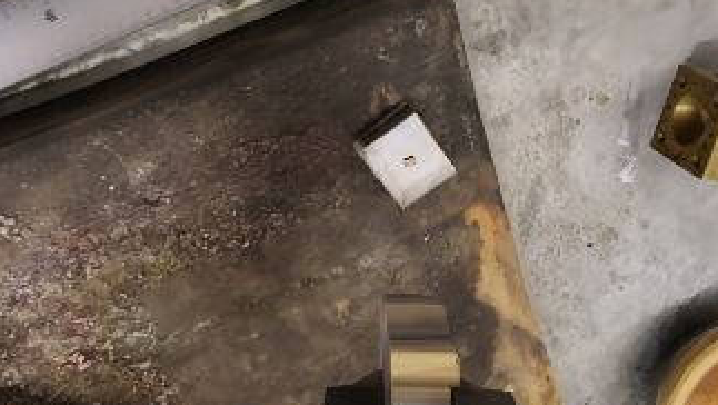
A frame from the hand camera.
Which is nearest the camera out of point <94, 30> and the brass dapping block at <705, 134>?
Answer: point <94, 30>
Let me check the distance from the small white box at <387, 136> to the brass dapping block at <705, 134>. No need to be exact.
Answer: about 0.13 metres
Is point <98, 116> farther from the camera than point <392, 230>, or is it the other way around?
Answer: point <392, 230>
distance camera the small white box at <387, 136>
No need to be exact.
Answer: about 0.32 metres
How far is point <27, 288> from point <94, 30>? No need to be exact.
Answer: about 0.09 metres
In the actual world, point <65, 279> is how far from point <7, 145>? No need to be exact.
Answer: about 0.05 metres
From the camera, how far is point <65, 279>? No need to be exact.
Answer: about 0.32 metres
